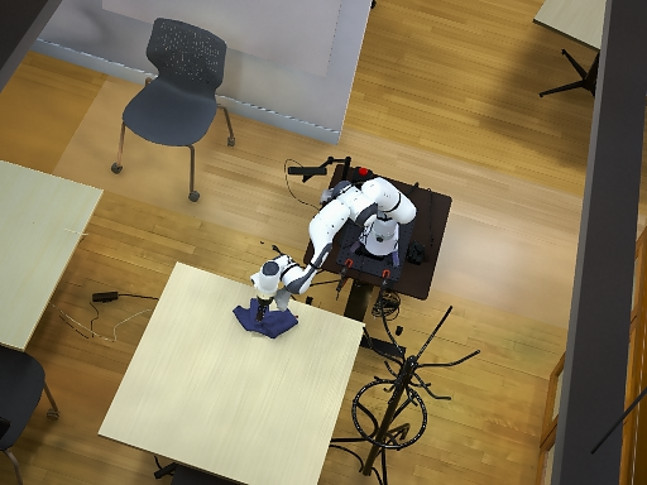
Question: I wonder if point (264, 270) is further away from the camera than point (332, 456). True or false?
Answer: False.

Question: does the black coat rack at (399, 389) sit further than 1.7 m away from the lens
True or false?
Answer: True.

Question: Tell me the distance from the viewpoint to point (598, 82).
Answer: Approx. 2.86 m.

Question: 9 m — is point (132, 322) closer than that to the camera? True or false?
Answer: True.

